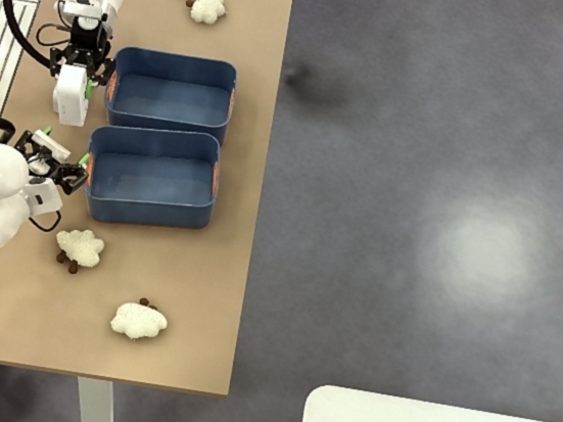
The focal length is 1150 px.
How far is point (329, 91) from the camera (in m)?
3.96
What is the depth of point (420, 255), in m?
3.62
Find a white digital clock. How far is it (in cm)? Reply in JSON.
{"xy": [71, 113], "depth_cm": 238.8}
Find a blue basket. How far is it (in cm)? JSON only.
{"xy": [136, 171], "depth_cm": 253.9}
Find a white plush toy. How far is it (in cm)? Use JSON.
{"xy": [85, 254], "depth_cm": 237.5}
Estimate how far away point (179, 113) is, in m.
2.65
